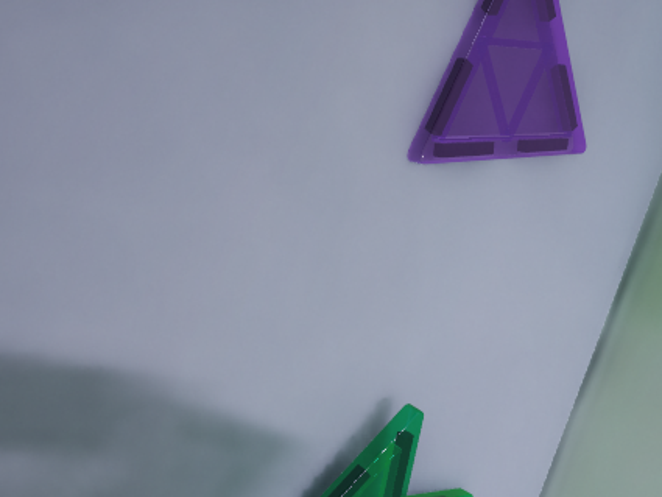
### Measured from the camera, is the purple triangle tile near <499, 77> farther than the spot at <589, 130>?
no

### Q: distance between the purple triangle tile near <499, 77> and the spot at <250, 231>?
80 millimetres

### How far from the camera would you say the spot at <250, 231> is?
172 millimetres

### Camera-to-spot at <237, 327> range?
175 millimetres

